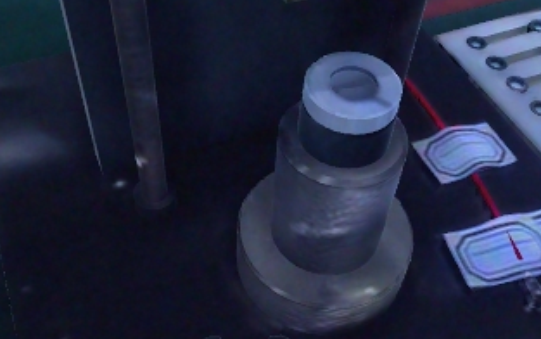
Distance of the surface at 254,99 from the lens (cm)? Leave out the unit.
25.8
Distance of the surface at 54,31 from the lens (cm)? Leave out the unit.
33.2
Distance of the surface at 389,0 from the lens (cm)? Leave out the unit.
24.8
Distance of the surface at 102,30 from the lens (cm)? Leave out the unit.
20.5
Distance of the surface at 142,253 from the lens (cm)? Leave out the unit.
23.4
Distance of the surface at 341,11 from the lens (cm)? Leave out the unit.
24.2
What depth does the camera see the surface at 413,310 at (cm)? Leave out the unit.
22.6
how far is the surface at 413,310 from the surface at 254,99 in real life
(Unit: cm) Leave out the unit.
9.7
